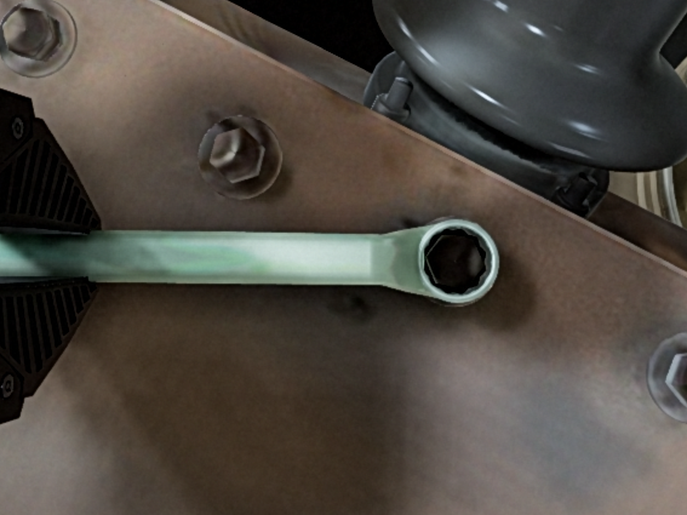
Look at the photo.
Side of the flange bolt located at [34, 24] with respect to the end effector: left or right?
left
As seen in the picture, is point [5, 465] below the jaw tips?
yes
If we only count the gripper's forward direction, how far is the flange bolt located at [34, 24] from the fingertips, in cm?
0.8
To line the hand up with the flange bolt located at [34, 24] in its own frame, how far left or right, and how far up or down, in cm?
1.1 left and 6.8 up
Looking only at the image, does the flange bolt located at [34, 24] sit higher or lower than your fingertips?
higher
